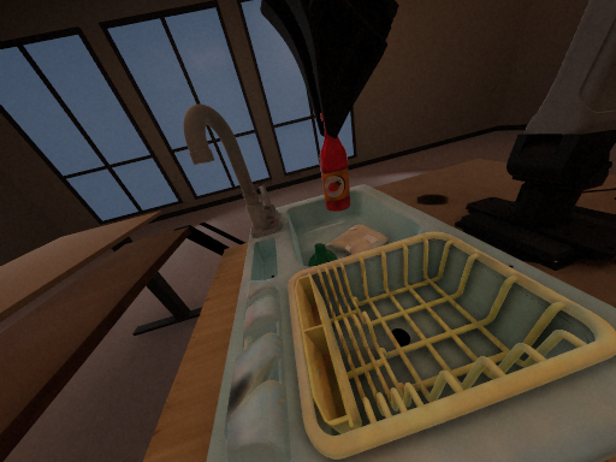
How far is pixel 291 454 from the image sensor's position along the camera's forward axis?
0.092 m

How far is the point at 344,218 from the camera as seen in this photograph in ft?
1.355

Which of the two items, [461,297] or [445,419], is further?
[461,297]

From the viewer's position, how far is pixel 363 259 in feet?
0.657

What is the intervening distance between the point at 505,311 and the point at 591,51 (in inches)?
12.39

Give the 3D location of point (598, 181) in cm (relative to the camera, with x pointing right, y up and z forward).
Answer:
(39.5, 6.8, 24.6)

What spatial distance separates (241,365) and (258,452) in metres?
0.041

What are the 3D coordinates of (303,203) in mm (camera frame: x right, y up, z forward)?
(-9, 58, 391)

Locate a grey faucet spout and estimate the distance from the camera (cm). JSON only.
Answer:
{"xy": [264, 215], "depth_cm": 29.4}

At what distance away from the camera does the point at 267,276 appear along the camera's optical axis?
10.63 inches

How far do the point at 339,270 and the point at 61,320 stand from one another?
354 mm

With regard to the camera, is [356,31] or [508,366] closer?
[508,366]

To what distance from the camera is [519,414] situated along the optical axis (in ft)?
0.286

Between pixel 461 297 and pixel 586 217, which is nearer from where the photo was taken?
pixel 461 297

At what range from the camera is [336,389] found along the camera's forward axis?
136 millimetres

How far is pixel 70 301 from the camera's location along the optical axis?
0.860 ft

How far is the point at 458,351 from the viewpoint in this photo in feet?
0.513

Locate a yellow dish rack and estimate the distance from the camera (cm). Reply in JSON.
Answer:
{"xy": [302, 289], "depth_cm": 19.2}

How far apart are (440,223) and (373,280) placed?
0.114m

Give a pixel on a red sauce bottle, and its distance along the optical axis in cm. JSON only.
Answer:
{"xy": [337, 167], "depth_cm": 20.0}
